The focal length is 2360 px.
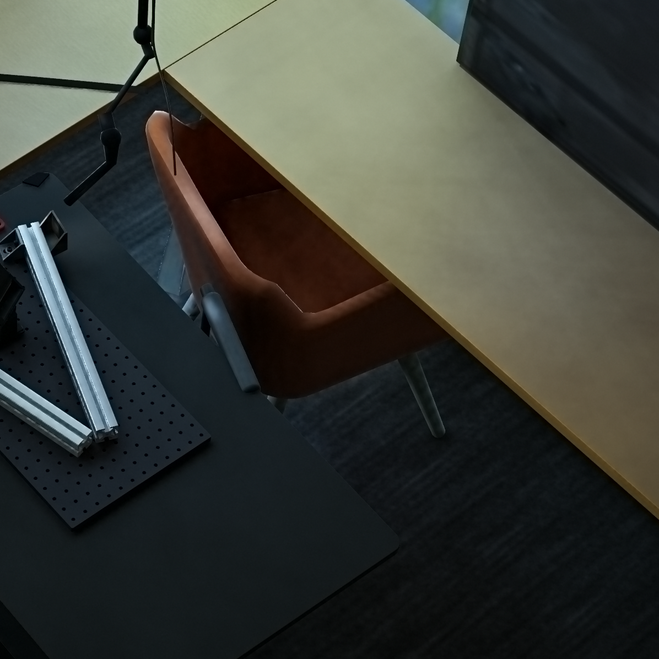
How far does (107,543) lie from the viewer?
12.904 feet

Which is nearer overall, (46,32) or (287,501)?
(287,501)

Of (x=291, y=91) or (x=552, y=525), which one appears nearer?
(x=291, y=91)

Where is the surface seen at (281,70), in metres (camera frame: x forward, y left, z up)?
(4.607, 0.093, 0.506)

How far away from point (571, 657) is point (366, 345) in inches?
30.69

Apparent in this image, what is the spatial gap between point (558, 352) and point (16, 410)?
3.231 ft

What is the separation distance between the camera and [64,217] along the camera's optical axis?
4.319m

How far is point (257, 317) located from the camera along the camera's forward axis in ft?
14.140

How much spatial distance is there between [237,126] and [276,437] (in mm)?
716

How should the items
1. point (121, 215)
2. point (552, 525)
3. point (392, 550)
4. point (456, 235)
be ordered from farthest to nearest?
point (121, 215), point (552, 525), point (456, 235), point (392, 550)

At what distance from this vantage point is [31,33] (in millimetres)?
4595

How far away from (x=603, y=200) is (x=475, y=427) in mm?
762

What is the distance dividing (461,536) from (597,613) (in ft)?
1.053

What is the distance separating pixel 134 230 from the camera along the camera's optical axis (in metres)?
5.288

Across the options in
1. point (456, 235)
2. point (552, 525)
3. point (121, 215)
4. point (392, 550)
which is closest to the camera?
point (392, 550)

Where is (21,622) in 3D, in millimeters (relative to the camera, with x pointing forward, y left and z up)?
(3830, 500, -476)

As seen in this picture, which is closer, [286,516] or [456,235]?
[286,516]

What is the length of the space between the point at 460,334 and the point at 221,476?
545mm

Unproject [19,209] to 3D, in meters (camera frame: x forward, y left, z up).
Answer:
(4.318, 0.567, 0.219)

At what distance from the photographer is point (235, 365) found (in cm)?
416.1

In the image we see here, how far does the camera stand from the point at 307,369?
4.513 meters

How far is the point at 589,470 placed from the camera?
16.519 feet

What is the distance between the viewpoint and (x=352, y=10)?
472.1 centimetres
